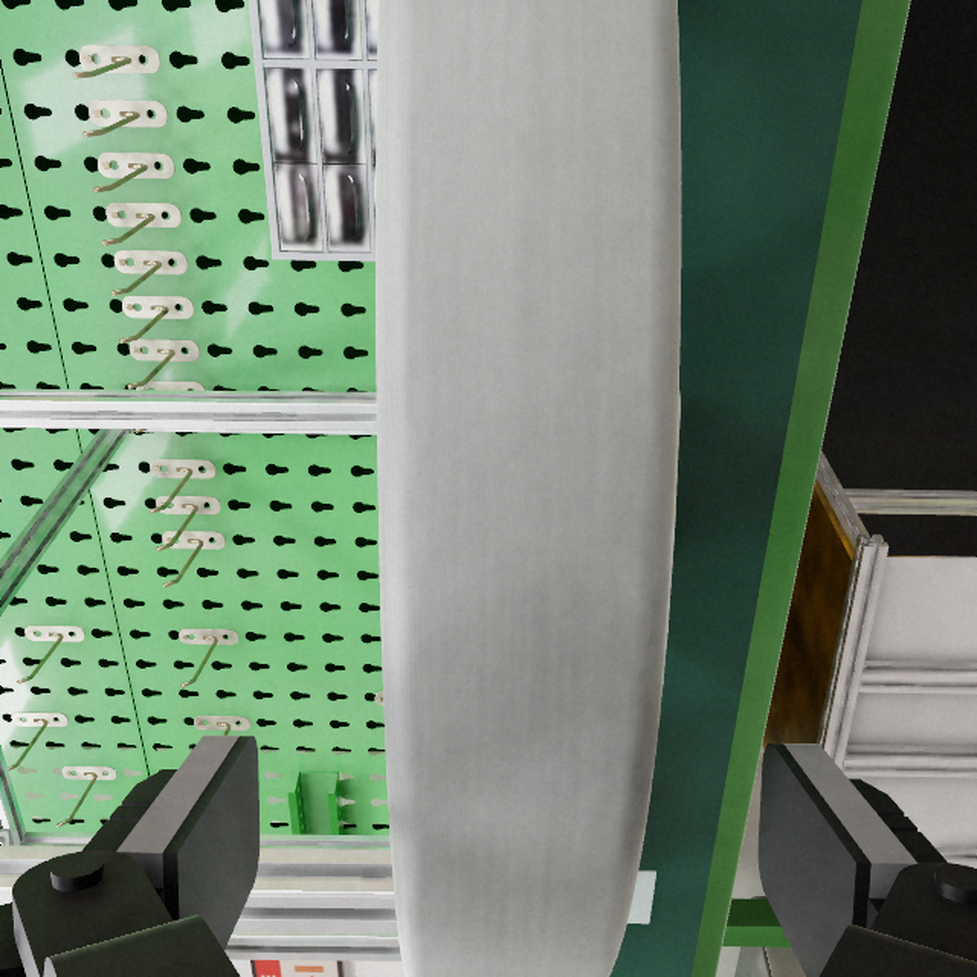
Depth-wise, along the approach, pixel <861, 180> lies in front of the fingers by 19.1 centimetres.
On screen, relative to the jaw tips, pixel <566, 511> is higher.
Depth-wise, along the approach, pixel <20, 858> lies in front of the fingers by 19.4 centimetres.
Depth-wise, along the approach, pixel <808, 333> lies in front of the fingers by 21.0 centimetres.
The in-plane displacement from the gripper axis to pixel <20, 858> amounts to 16.5 centimetres to the left and 11.1 centimetres down.
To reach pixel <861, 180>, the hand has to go right.
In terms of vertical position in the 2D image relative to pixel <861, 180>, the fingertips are further down.
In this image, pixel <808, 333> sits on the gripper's right.
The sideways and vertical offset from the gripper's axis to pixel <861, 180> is 11.2 centimetres to the right and 11.5 centimetres up.
